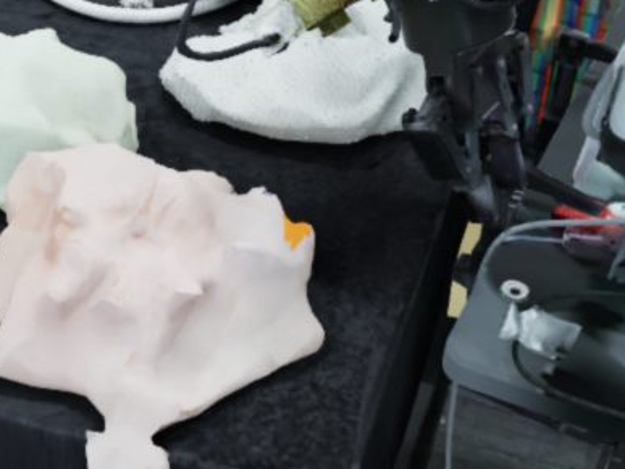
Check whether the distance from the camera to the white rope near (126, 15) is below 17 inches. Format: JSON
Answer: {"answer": false}
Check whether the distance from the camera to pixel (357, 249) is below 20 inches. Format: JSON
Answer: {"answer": false}
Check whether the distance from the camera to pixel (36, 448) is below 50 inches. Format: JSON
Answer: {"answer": true}
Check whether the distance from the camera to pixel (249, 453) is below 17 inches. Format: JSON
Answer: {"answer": false}
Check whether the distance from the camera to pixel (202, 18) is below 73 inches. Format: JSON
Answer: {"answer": true}
